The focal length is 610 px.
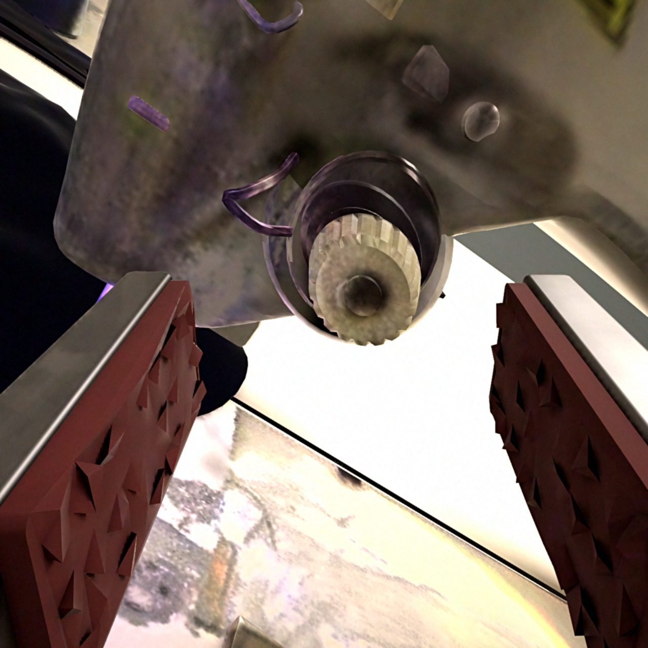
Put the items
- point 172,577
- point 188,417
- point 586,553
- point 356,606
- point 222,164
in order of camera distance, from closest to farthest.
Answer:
point 586,553 → point 188,417 → point 222,164 → point 172,577 → point 356,606

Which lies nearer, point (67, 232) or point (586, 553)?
point (586, 553)

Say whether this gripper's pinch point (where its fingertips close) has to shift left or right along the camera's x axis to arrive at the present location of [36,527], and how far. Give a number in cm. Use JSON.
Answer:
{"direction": "left", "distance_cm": 1.9}

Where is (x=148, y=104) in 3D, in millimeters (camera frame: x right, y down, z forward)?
(-31, -39, 108)

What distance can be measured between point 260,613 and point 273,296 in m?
0.120

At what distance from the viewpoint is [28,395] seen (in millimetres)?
45

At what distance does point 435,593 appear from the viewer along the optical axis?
0.257 metres

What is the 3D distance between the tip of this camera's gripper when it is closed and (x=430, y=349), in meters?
0.446

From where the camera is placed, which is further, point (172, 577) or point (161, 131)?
point (172, 577)

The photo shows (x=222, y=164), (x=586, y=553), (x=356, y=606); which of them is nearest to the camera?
(x=586, y=553)

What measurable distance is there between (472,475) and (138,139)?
0.311 metres

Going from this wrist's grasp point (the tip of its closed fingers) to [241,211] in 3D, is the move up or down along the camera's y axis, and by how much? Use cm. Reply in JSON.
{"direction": "up", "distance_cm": 2.0}

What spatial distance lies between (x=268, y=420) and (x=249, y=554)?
0.079m

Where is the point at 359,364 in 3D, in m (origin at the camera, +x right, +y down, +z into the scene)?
(0.023, 0.026, 0.397)

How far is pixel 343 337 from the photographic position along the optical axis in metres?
0.087

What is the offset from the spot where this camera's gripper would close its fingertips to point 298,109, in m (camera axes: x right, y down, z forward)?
(-0.007, -0.038, 0.027)

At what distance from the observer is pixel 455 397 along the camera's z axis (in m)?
0.457

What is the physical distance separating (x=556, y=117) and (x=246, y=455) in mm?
193

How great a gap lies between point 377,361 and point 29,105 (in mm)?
269

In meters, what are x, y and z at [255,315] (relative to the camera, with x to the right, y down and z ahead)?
(-0.015, -0.002, 0.131)

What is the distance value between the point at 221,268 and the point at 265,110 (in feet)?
0.117

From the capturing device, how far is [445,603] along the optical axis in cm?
25.6

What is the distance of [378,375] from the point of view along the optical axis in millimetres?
402

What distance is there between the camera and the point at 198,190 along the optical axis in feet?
0.379

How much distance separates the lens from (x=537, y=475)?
5.6cm

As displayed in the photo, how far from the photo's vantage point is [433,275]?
0.368 ft

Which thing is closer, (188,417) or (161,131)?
(188,417)
